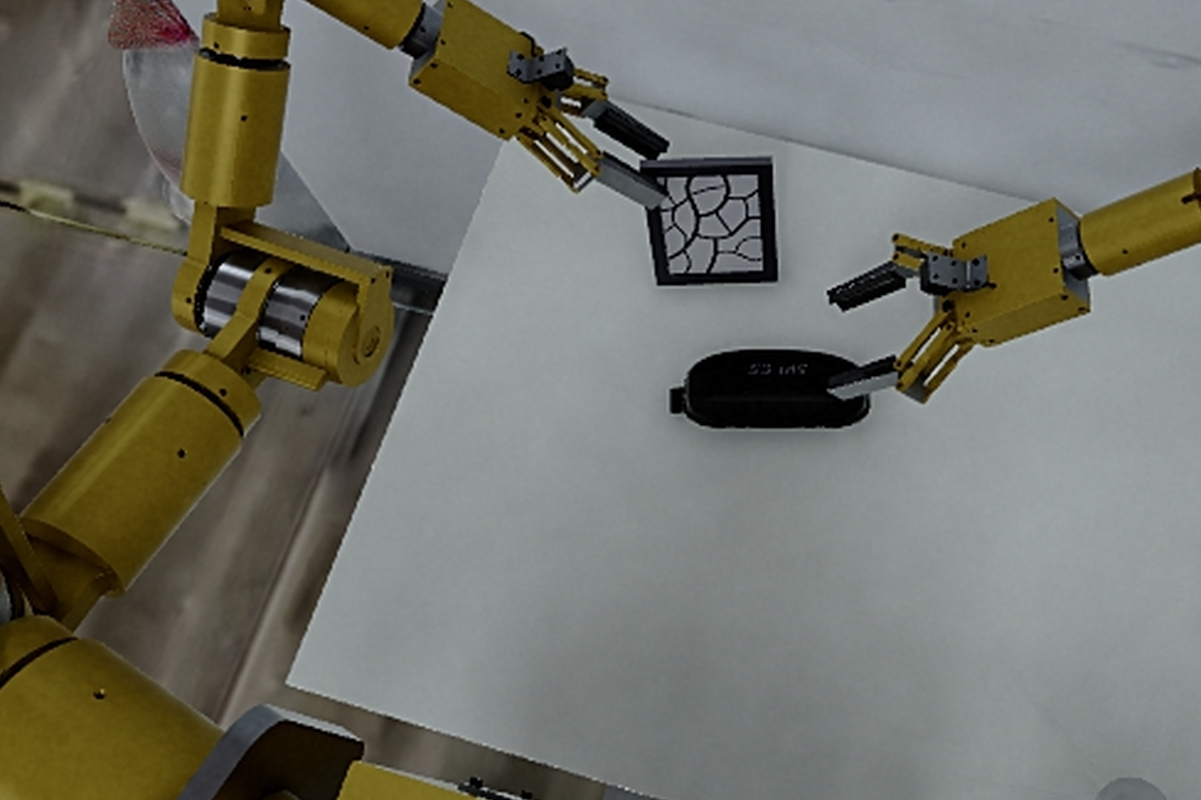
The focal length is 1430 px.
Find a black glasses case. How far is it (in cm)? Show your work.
Location: (719, 377)
Opposite edges: (770, 350), (770, 428)
Span in pixels = 428 − 350 = 78 px
True span ≈ 7.0 cm
Distance = focal length × true span / span in pixels = 1430 × 7.0 / 78 = 128.3 cm
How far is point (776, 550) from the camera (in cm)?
125.3
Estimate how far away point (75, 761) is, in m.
0.73
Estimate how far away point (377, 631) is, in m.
1.23
